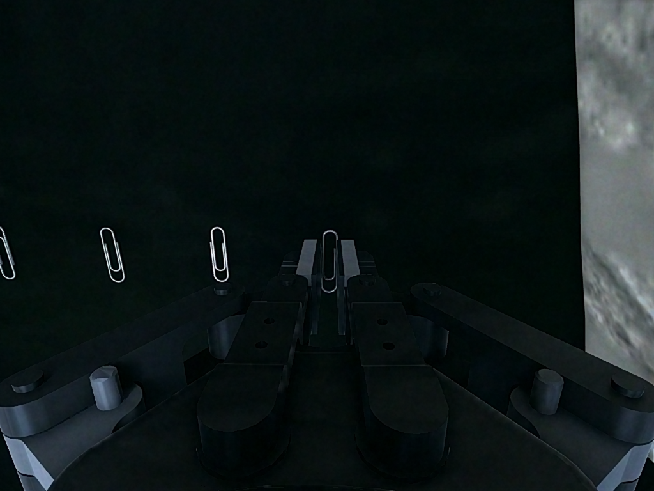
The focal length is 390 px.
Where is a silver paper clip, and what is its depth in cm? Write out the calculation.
Position in the image: (110, 266)
Opposite edges: (106, 227), (119, 282)
Size in pixels = √((119 − 106)² + (282 − 227)²) = 57 px
Real size ≈ 2.8 cm
Distance from the camera = focal length × real size ÷ size in pixels = 390 × 2.8 ÷ 57 = 19.2 cm
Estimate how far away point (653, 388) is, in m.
0.073
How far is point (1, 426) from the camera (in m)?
0.072
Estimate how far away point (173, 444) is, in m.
0.063
